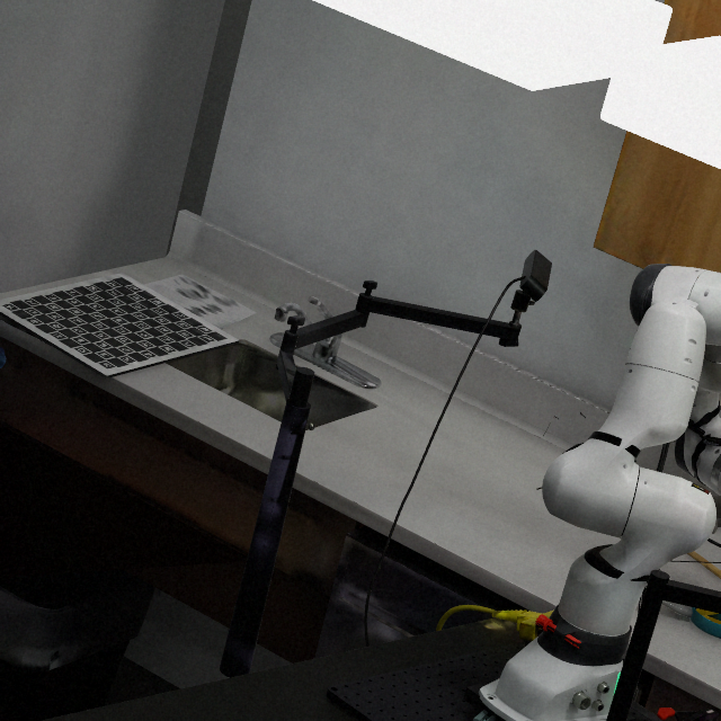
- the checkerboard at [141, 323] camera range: 5.2 metres
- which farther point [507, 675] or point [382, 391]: Point [382, 391]
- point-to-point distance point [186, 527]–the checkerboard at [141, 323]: 0.5 metres
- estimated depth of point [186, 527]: 5.0 metres
